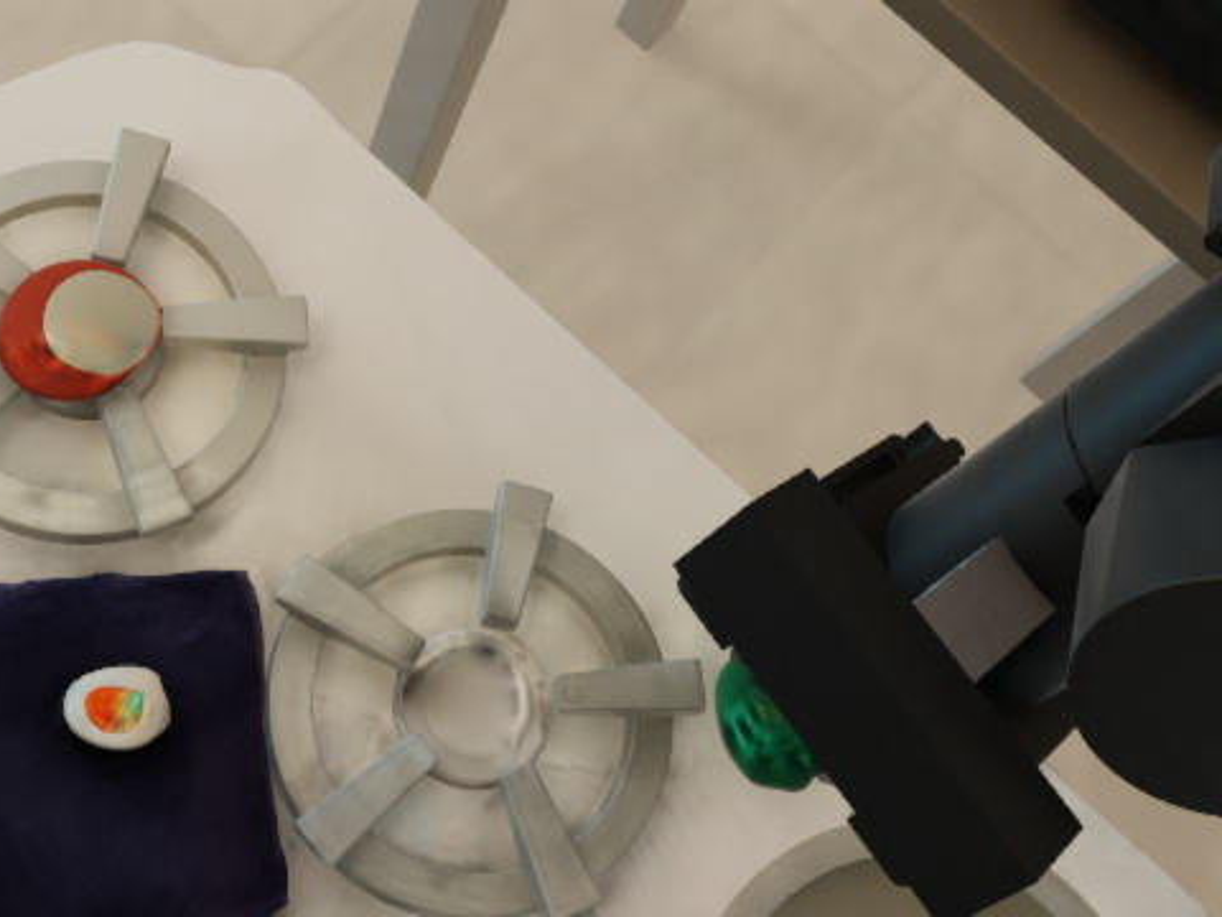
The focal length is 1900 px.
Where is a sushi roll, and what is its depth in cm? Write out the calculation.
Pixel: (133, 729)
Edges: (66, 739), (167, 689)
Size in the image = √((167 - 66)² + (739 - 689)²) = 113 px
True size ≈ 3.3 cm
Distance from the camera = focal length · true size / size in the image = 1900 · 3.3 / 113 = 55.5 cm
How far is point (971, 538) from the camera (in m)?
0.429
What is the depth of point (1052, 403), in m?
0.425
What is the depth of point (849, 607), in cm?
37.6
